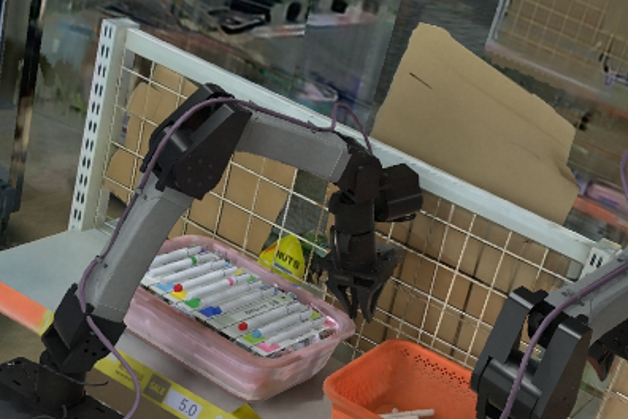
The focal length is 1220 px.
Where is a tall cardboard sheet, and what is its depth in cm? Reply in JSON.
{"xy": [459, 105], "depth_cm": 180.2}
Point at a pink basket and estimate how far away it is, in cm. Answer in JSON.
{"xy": [153, 322], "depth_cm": 184.9}
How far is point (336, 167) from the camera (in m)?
1.63
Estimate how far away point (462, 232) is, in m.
1.86
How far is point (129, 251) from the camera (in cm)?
154.1
